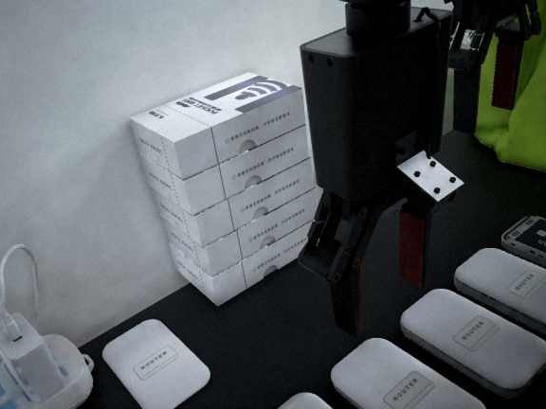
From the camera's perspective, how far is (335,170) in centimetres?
33.1

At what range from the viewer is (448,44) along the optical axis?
1.090ft

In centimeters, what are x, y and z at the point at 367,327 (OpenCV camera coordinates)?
(8.5, 11.1, 48.4)

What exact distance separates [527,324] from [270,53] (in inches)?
14.14

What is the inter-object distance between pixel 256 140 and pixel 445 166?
331 millimetres

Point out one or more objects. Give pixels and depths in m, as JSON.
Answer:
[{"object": "small white router", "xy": [160, 362], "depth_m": 0.470}, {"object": "white rounded slab", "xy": [523, 287], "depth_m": 0.477}, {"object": "white box", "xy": [224, 249], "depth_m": 0.505}]

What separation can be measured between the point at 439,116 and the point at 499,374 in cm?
20.1

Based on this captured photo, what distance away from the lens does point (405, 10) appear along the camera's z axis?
0.980 feet

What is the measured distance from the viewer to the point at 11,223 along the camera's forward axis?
17.78 inches

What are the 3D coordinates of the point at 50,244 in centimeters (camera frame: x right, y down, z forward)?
(-20.6, 3.7, 48.2)

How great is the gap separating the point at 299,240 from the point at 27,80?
0.304 metres

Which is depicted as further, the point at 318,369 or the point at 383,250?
the point at 383,250

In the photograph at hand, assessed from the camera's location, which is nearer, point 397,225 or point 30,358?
point 30,358

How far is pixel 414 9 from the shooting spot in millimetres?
341

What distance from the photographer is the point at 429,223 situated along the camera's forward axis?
41.8 cm

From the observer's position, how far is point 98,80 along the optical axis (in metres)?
0.456

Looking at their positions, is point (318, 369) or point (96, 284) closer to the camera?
point (318, 369)

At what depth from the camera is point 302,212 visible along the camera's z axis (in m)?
0.557
